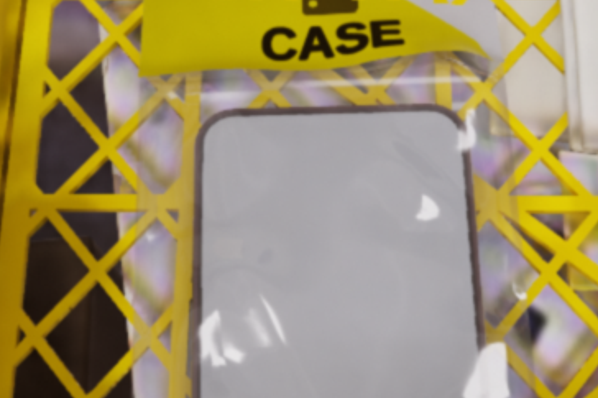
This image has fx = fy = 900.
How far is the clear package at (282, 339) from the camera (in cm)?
22.6
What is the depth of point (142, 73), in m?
0.250
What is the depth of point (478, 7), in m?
0.260
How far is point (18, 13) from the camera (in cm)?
26.1
